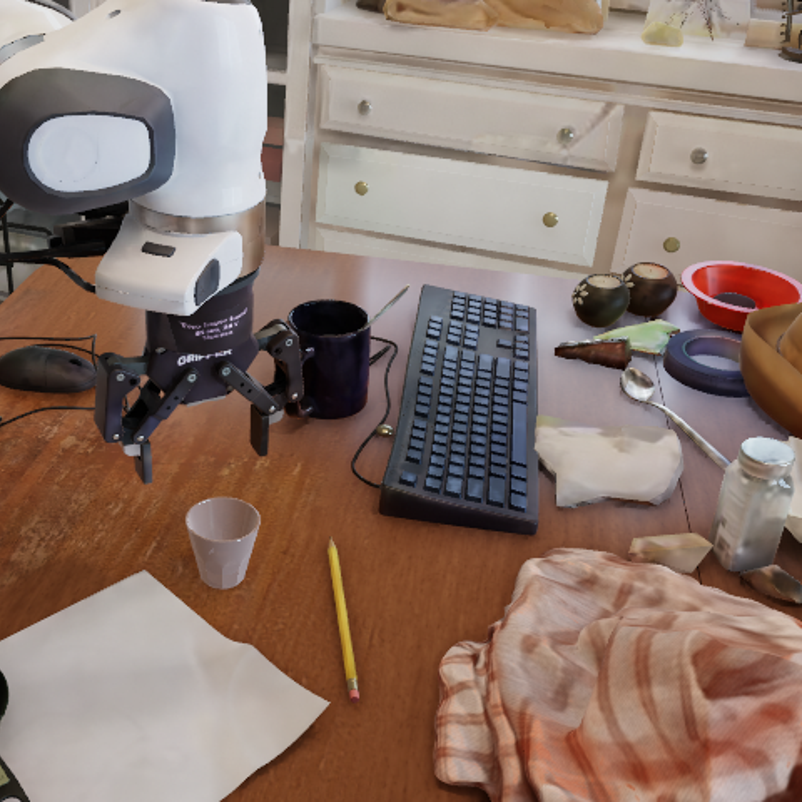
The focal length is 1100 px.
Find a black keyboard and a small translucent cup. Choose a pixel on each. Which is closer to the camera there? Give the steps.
Black keyboard: at (461, 370), depth ≈ 114.9 cm
Small translucent cup: at (224, 553), depth ≈ 84.5 cm
Depths: 84.5 < 114.9
Closer to the camera: small translucent cup
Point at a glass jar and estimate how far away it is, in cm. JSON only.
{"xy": [756, 540], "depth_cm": 89.4}
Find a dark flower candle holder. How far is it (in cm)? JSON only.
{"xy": [657, 299], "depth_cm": 129.3}
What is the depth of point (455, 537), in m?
0.944
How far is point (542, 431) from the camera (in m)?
1.062
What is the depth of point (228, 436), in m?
1.071
